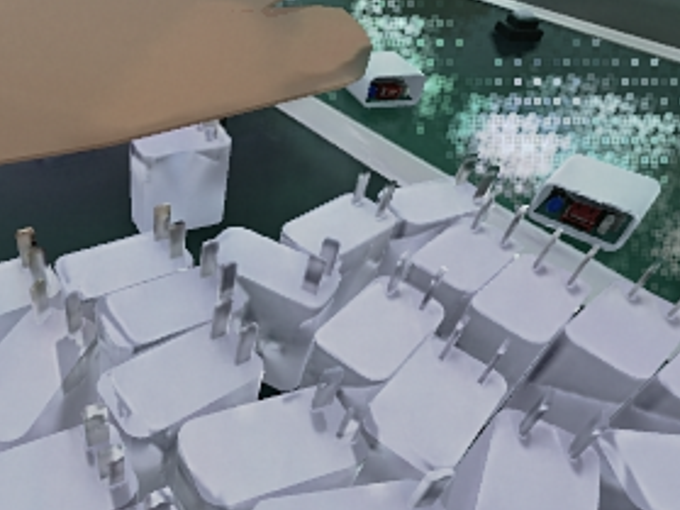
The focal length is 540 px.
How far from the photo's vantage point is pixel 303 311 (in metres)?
0.20

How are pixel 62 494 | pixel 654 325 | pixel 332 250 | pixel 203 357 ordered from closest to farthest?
pixel 62 494 < pixel 203 357 < pixel 332 250 < pixel 654 325

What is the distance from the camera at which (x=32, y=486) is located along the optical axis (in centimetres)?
11.7

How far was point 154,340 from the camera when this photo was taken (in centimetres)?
16.5

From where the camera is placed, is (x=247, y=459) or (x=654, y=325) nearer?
(x=247, y=459)

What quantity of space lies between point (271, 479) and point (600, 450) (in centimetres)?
9.5

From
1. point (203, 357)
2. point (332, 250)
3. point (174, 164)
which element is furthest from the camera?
point (174, 164)

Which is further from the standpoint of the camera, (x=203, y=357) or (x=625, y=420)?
(x=625, y=420)

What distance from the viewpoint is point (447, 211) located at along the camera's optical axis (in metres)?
0.27

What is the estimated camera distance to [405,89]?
0.49 m

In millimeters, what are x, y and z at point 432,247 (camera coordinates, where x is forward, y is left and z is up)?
(240, -32, 2)

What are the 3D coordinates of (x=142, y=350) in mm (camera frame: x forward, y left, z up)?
(163, 64, -32)

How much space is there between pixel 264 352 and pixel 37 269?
0.314ft

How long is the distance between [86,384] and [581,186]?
1.017 feet

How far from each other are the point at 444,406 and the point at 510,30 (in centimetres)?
59.6

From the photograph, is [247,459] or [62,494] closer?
[62,494]

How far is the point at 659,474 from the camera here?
17.8 cm

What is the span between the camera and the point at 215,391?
0.512ft

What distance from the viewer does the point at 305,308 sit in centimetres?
19.7

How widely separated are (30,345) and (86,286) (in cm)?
3.2

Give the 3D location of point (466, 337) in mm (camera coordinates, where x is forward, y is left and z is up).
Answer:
(222, -41, -32)

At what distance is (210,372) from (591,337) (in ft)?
0.43

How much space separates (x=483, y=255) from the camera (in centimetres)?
24.4
